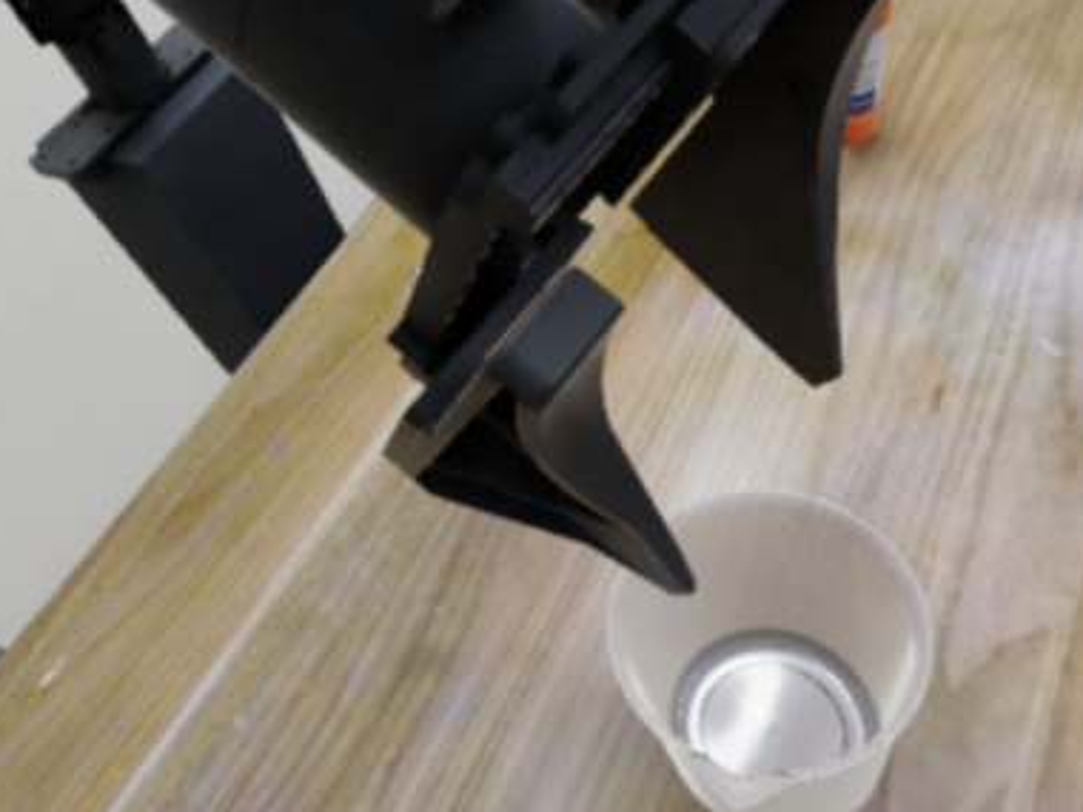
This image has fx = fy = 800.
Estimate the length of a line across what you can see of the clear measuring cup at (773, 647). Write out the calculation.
Real span ~ 8.0 cm
Edges: (675, 765), (874, 529)
Span in the image = sqrt((874 - 675)**2 + (765 - 529)**2) = 309 px
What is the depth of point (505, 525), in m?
0.346
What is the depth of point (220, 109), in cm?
65.2
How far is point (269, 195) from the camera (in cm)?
71.9
